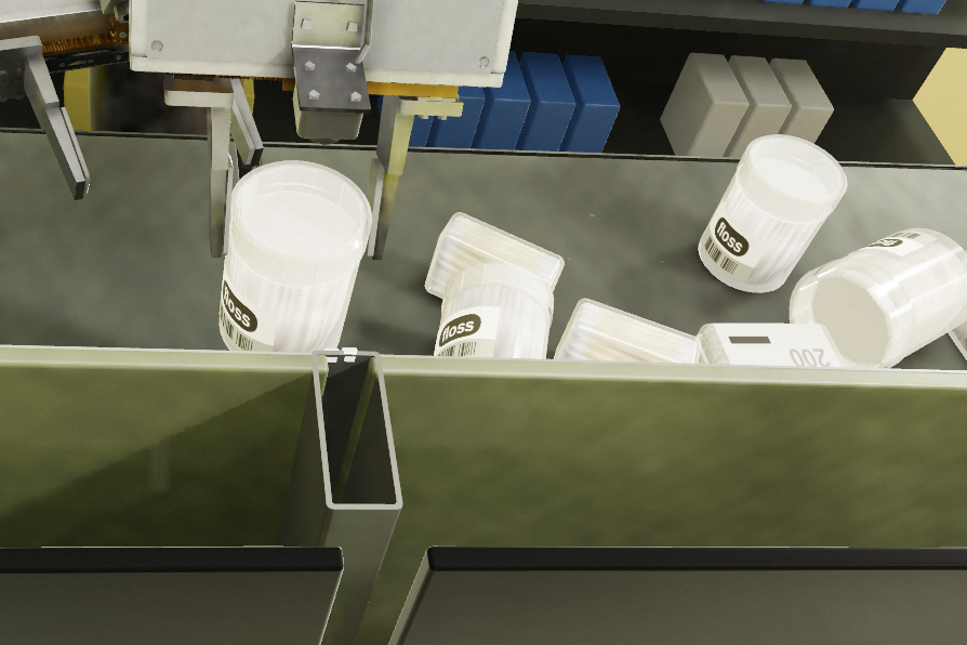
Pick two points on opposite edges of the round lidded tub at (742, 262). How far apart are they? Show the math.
Physical span ≈ 6.0 cm
Opposite edges: (712, 216), (798, 261)
Span in the image = √((798 − 712)² + (261 − 216)²) = 97 px
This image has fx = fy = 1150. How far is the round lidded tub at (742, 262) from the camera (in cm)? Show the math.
Distance from the camera = focal length × physical span / span in the image = 1150 × 6.0 / 97 = 71.1 cm
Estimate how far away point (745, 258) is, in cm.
72.2
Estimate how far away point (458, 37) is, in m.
0.456
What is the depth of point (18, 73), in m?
0.559
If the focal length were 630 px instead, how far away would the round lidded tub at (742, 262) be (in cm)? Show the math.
Distance from the camera = focal length × physical span / span in the image = 630 × 6.0 / 97 = 39.0 cm
